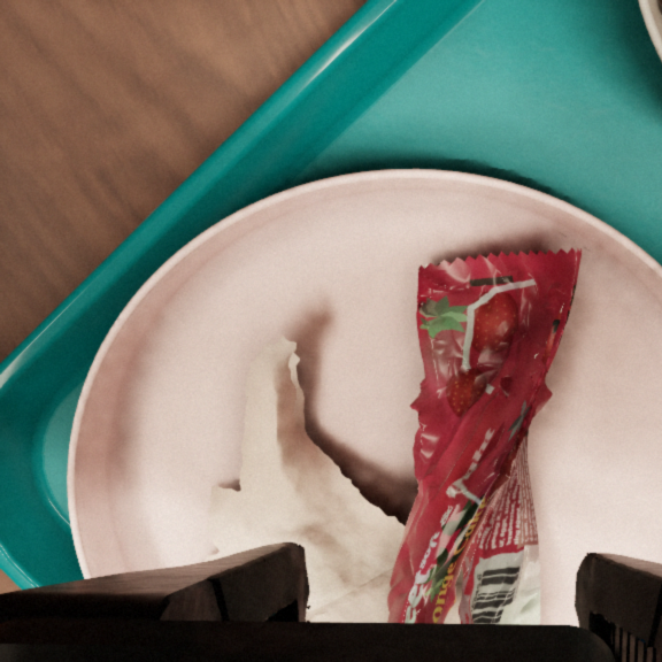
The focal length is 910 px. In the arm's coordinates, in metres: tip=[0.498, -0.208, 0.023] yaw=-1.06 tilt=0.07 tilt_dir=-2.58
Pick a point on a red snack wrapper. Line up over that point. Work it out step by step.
Red snack wrapper: at (470, 385)
Going straight down, the gripper lands at: (441, 464)
Error right in the picture ≈ 0.008 m
Error up in the picture ≈ 0.018 m
Picture right, in the arm's axes = (cos(yaw), sin(yaw)) = (cos(-1.06), sin(-1.06)) = (0.489, -0.872)
Picture up, in the arm's axes = (-sin(yaw), cos(yaw)) = (0.872, 0.489)
Move = error right * picture right + error up * picture up = 0.008 * (0.489, -0.872) + 0.018 * (0.872, 0.489) = (0.020, 0.002) m
New position = tip + move = (0.498, -0.208) + (0.020, 0.002) = (0.518, -0.206) m
Distance to move = sqrt(0.020^2 + 0.002^2) = 0.02010 m
Lined up before moving (within 0.02 m)? 0.02010 >= 0.02, so no
